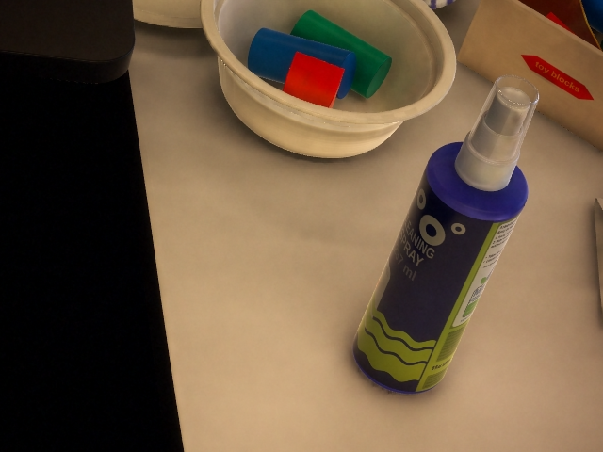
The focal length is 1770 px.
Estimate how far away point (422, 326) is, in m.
0.888
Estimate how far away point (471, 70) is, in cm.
114.3
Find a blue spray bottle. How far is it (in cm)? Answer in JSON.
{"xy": [413, 351], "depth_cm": 90.1}
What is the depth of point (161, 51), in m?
1.076
